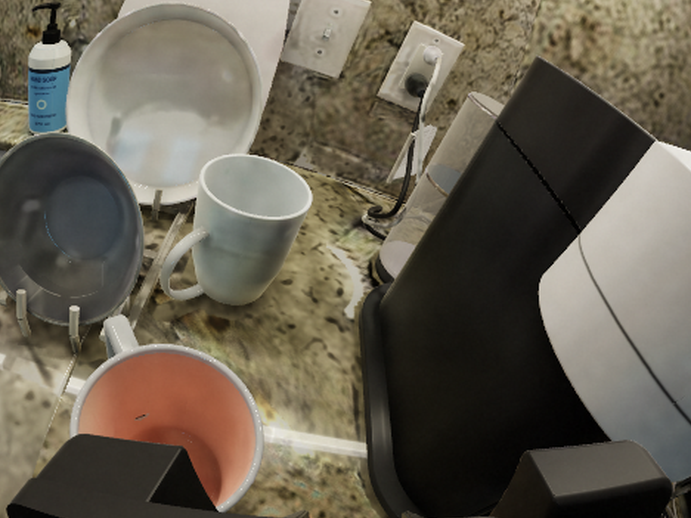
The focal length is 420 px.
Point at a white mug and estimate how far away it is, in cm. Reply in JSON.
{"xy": [232, 230], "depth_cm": 29.3}
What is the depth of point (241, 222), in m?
0.286
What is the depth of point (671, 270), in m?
0.114
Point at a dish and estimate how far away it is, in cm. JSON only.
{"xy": [80, 210], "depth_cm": 27.3}
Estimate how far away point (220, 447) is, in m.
0.256
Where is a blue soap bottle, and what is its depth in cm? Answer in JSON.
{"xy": [49, 74], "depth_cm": 35.9}
